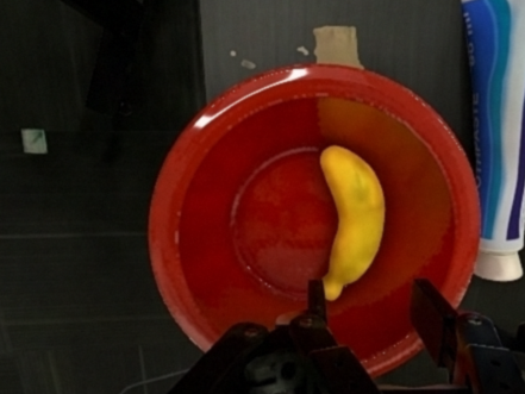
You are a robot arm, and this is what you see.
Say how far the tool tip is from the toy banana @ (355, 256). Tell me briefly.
Roughly 5.2 cm.
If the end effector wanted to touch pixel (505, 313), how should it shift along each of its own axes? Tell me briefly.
Approximately 12.2 cm to the right, 5.6 cm down and 8.7 cm forward.
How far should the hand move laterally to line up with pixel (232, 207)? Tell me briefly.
7.3 cm to the left.
